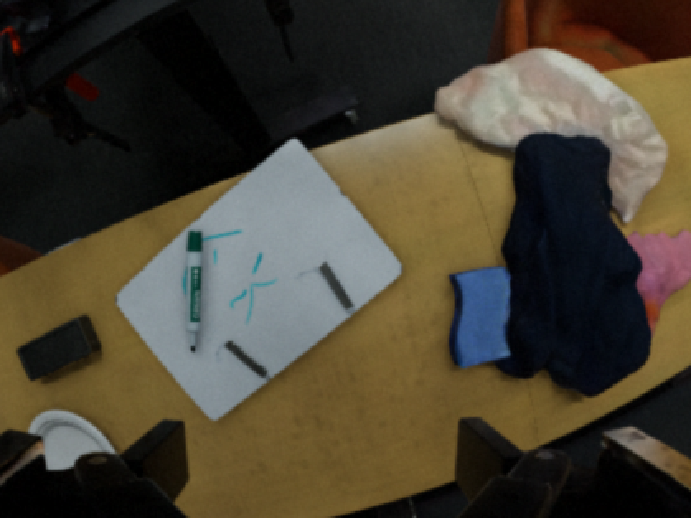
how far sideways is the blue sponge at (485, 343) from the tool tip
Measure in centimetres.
right 19.3
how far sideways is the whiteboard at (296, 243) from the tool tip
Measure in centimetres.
left 2.6
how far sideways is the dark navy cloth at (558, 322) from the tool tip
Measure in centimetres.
right 26.8
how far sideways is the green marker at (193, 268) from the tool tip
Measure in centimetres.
left 14.2
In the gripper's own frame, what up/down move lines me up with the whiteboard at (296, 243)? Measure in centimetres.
up 9.9
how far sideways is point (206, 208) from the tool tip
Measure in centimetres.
left 13.3
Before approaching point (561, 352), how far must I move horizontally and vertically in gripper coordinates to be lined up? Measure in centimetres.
right 27.9, then down 2.8
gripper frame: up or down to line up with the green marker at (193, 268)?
up
